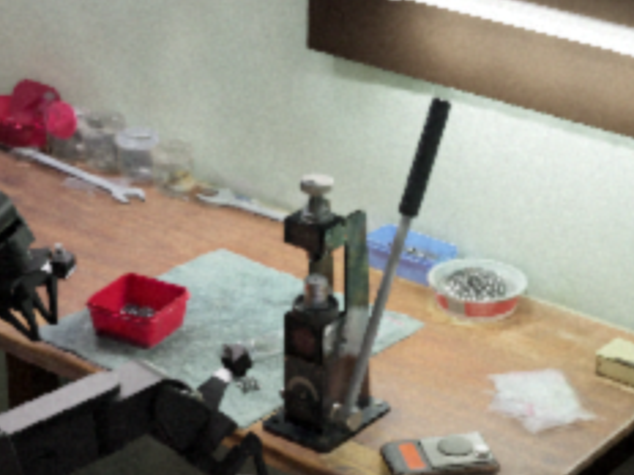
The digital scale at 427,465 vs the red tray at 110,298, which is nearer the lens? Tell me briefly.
Should be the digital scale.
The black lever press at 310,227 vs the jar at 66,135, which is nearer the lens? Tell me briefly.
Should be the black lever press.
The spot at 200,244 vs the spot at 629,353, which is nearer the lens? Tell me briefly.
Should be the spot at 629,353.
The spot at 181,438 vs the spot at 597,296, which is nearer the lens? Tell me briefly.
Should be the spot at 181,438.
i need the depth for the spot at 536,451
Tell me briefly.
Roughly 245 cm from the viewpoint.
